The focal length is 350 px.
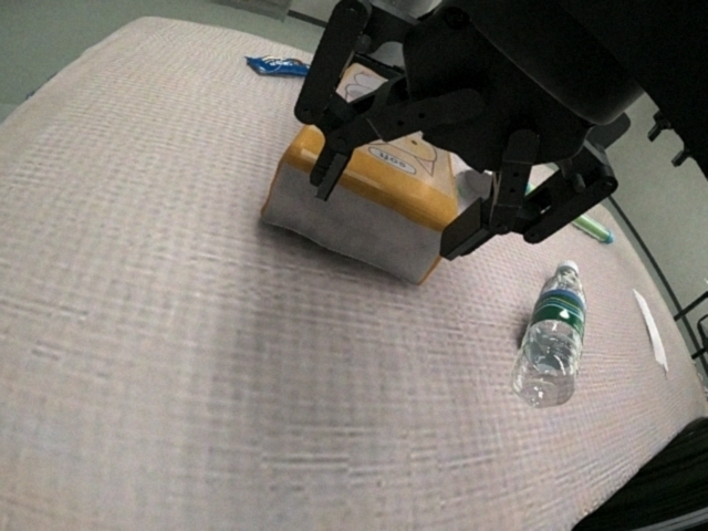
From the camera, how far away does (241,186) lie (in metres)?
0.280

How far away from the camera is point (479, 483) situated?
0.666ft

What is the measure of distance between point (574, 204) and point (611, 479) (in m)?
0.331

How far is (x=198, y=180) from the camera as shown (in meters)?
0.262

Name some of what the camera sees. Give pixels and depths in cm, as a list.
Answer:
- clear plastic bottle (549, 334): 26.1 cm
- white paper tag (659, 354): 49.8 cm
- toy water gun (587, 222): 63.1 cm
- blue snack packet (291, 64): 45.5 cm

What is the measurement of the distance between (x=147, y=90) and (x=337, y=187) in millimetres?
269

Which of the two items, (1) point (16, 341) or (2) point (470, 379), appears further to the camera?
(2) point (470, 379)

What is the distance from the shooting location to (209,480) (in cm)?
14.3

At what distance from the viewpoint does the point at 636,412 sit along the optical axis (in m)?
0.347

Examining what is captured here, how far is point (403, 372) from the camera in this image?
23.8cm

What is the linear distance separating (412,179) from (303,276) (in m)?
0.108

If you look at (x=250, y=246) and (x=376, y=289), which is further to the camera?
(x=376, y=289)

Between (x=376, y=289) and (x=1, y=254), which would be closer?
(x=1, y=254)

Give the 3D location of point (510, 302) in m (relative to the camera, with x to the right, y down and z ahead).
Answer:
(0.168, 0.040, 0.350)

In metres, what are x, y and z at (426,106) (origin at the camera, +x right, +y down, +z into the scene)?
(0.026, -0.057, 0.115)

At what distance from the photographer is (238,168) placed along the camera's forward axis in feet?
0.957

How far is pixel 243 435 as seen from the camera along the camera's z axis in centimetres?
16.6

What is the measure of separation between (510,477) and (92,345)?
295 mm
